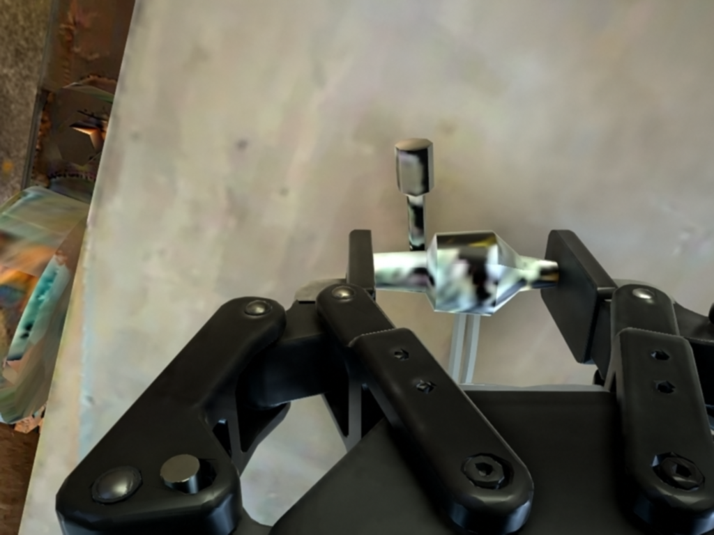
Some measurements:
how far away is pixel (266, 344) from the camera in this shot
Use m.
0.115 m.

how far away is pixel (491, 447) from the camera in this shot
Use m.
0.079 m.

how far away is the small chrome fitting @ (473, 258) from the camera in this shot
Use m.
0.153 m.

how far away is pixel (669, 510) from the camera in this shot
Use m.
0.072 m.

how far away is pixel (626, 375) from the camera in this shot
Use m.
0.094 m.

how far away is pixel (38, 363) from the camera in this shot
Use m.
0.264 m.

